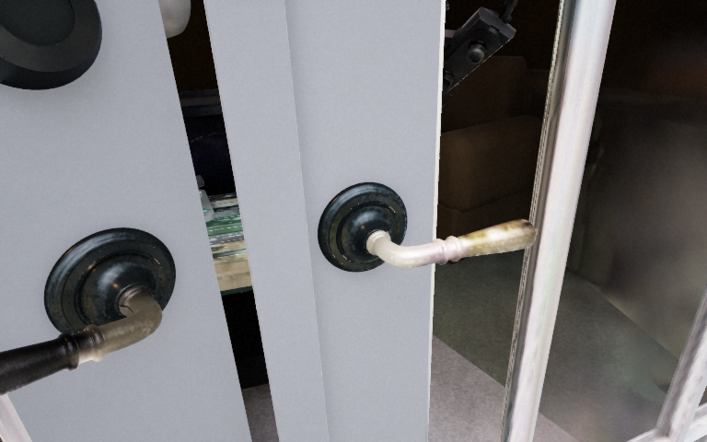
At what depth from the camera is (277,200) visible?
251 mm

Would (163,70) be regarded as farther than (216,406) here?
No

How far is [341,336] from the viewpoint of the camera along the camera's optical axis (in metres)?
0.33

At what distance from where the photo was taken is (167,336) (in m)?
0.27

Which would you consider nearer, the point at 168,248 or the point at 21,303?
the point at 21,303

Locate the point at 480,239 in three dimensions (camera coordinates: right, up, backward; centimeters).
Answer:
(8.2, -1.2, -26.4)

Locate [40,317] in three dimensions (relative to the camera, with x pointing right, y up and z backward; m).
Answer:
(-0.163, -0.050, -0.213)

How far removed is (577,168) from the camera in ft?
1.19

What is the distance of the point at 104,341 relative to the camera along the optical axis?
178 millimetres

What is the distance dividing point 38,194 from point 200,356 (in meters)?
0.15

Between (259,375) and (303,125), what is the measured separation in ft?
3.27

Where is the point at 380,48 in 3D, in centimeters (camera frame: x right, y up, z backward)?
(1.7, 10.7, -25.5)

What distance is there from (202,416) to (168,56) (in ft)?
0.84

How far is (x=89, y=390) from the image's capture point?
241 mm

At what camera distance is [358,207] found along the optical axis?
0.28 m

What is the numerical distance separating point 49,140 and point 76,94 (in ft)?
0.09

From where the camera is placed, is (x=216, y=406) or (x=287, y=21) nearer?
(x=287, y=21)

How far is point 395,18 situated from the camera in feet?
0.82

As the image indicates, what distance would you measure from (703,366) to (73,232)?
0.82 meters

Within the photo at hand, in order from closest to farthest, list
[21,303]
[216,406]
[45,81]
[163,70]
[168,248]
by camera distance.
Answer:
1. [45,81]
2. [21,303]
3. [163,70]
4. [168,248]
5. [216,406]

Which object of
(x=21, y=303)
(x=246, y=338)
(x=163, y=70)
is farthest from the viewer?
(x=246, y=338)

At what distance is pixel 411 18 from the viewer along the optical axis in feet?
0.84

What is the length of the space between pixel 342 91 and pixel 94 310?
0.621 feet
